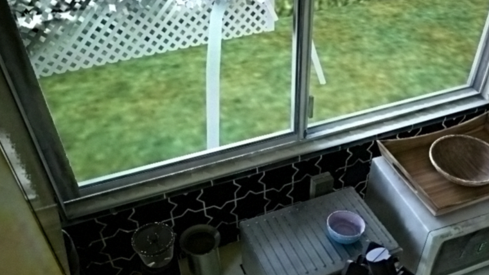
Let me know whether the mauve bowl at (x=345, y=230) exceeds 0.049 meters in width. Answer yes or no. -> Yes.
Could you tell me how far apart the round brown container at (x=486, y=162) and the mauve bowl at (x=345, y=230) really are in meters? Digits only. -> 0.57
